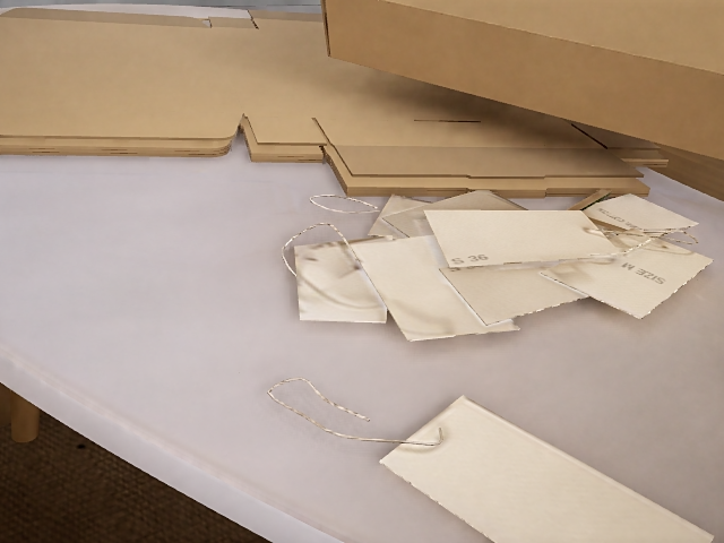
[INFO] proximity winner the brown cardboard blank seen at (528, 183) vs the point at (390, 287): the point at (390, 287)
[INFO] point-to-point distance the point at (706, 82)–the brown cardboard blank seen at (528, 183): 11.2 cm
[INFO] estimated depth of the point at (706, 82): 40.1 cm
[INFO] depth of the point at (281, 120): 51.9 cm
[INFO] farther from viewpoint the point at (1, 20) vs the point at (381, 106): the point at (1, 20)
